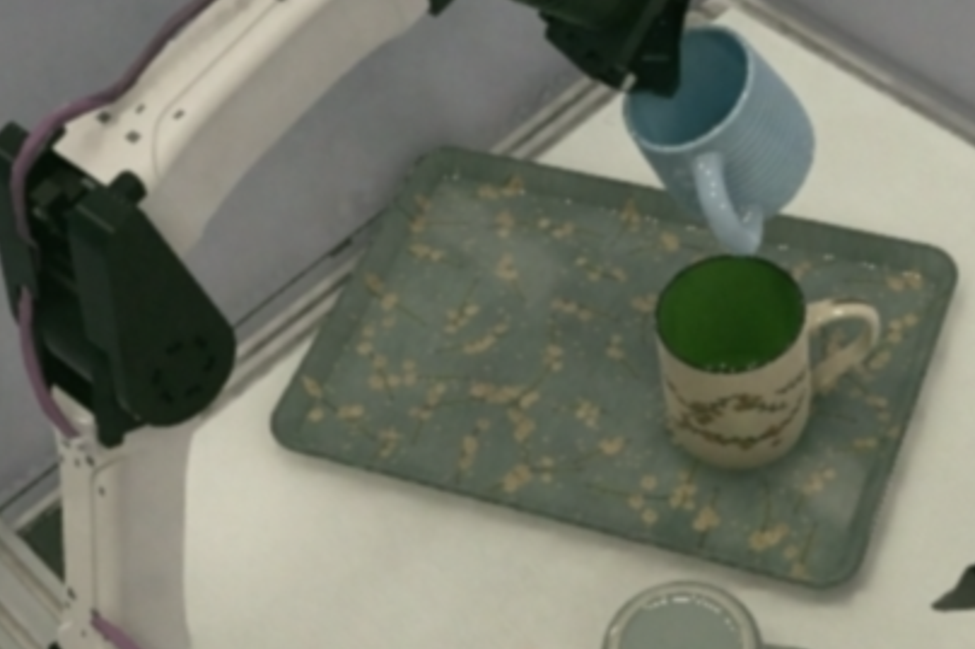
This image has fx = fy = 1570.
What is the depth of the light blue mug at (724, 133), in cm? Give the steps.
Real size ≈ 9.7 cm
Edge pixels: (668, 190), (781, 77)
Apparent size = sqrt((781 - 668)^2 + (190 - 77)^2) = 160 px
Depth = focal length * real size / apparent size = 1570 * 9.7 / 160 = 95.2 cm
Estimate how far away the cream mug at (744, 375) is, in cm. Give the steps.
Real size ≈ 14.5 cm
Edge pixels: (709, 465), (786, 270)
Apparent size = sqrt((786 - 709)^2 + (465 - 270)^2) = 210 px
Depth = focal length * real size / apparent size = 1570 * 14.5 / 210 = 108.4 cm
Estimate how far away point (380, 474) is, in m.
1.106
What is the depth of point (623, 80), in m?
0.897
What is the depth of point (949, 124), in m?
1.280
